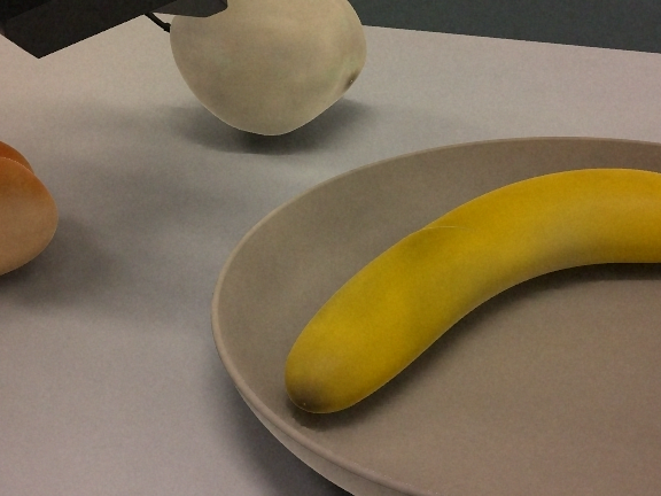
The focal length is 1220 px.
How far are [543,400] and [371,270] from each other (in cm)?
6.6

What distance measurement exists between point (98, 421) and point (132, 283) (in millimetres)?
87

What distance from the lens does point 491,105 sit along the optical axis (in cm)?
59.0

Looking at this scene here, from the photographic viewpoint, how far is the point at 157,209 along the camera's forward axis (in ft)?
1.665

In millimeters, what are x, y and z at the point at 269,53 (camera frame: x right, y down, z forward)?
(-26, -83, 520)

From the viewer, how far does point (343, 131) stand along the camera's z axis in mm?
571

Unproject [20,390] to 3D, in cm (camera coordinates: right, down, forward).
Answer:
(-10.1, 4.6, 39.4)

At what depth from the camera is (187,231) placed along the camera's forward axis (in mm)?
488

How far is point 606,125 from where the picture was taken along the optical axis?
1.837 feet

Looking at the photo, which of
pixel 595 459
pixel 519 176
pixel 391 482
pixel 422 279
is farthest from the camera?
pixel 519 176

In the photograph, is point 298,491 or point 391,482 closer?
point 391,482

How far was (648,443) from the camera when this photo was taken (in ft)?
1.134

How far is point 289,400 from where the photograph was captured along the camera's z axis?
367mm

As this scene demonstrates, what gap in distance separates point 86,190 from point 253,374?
0.631ft

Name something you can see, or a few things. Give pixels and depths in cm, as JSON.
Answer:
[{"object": "yellow banana", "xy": [446, 279], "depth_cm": 38.3}]

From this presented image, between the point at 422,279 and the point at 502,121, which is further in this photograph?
the point at 502,121

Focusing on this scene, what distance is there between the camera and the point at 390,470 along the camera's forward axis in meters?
0.340

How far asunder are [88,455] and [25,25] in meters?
0.129
